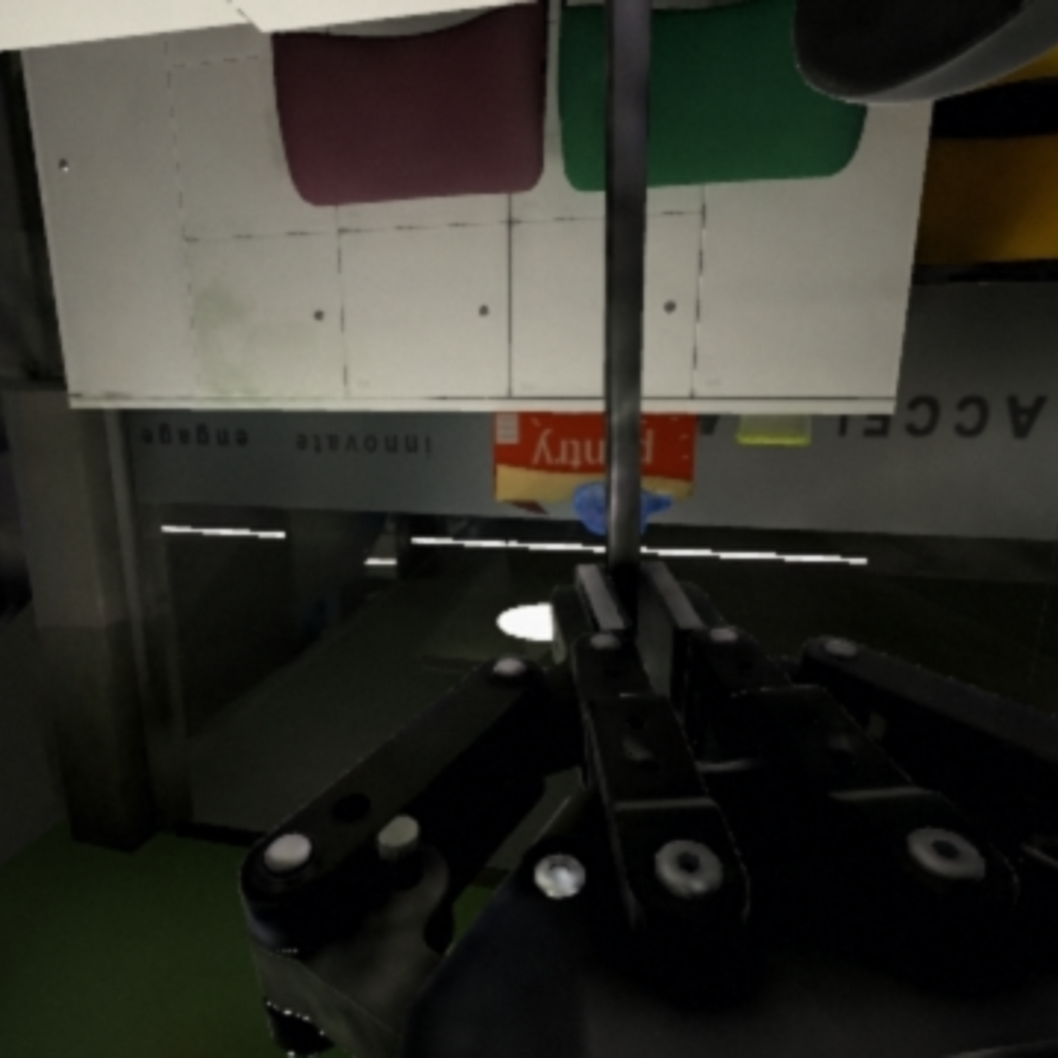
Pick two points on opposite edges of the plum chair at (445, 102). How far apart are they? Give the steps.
Actual size: about 47.8 cm
Edge pixels: (278, 114), (546, 95)
Size in pixels = sqrt((546 - 278)^2 + (114 - 95)^2) = 269 px
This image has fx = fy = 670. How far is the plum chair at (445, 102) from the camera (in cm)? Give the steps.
Depth = focal length * actual size / size in pixels = 670 * 47.8 / 269 = 119.1 cm
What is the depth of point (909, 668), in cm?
11.0
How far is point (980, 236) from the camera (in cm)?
144.8
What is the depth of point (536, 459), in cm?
167.0
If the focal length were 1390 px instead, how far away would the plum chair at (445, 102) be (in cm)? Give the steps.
Depth = focal length * actual size / size in pixels = 1390 * 47.8 / 269 = 247.0 cm
